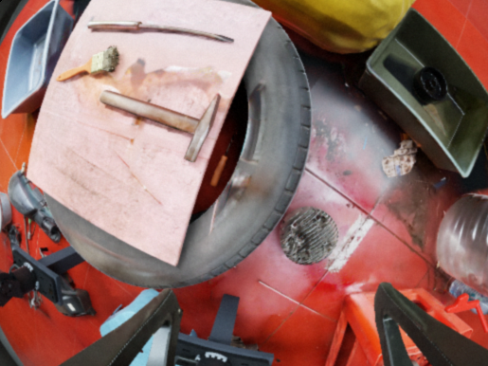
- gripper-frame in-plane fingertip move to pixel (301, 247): right: 6 cm, down: 26 cm
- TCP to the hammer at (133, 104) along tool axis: 26 cm
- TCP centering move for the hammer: left: 21 cm, up: 7 cm
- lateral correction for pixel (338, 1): right
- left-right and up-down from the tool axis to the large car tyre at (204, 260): left: 11 cm, down: 17 cm
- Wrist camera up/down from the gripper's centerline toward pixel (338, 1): up
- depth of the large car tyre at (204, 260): 34 cm
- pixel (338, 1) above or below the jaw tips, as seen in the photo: above
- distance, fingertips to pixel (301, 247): 42 cm
